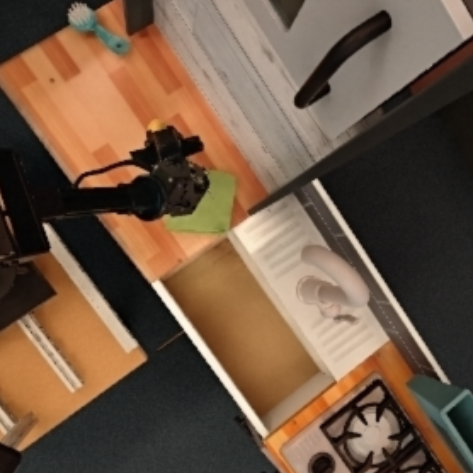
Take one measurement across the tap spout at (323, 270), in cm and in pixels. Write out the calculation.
Actual size ≈ 10.5 cm
Edges: (302, 250), (360, 307)
Size in pixels = sqrt((360 - 302)^2 + (307 - 250)^2) = 81 px
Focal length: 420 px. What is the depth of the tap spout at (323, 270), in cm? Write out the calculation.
Distance = focal length * actual size / size in pixels = 420 * 10.5 / 81 = 54.4 cm
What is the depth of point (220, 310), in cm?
82.4
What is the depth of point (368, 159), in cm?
137.0
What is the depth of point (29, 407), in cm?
65.7
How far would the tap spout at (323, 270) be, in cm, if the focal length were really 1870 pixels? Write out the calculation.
Distance = focal length * actual size / size in pixels = 1870 * 10.5 / 81 = 242.4 cm
